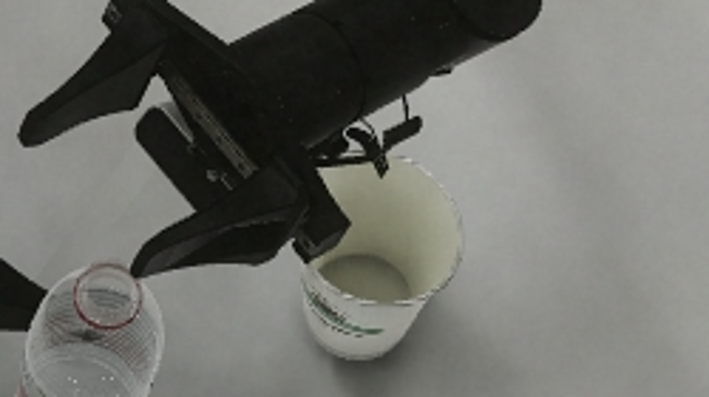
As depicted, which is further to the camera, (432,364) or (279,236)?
(432,364)

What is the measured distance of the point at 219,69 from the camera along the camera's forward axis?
1363 millimetres

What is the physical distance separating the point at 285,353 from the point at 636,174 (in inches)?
8.75

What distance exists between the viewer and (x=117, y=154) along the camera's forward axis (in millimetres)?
1714

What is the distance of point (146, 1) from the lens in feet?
4.53

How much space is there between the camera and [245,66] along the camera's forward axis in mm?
1354

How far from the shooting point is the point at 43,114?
1326mm

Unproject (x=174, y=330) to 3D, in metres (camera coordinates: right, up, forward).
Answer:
(-0.095, -0.070, 1.678)

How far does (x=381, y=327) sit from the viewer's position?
161.3 cm

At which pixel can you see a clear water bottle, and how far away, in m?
[66,392], 1.479 m

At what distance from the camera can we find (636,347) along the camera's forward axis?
1697 mm

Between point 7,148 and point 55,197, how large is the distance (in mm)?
38

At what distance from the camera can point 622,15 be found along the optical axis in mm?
1773

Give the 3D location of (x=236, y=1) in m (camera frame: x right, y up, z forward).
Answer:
(-0.065, 0.110, 1.755)

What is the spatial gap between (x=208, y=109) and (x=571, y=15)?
0.45 metres

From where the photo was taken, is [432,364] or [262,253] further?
[432,364]

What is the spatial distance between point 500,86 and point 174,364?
244 mm
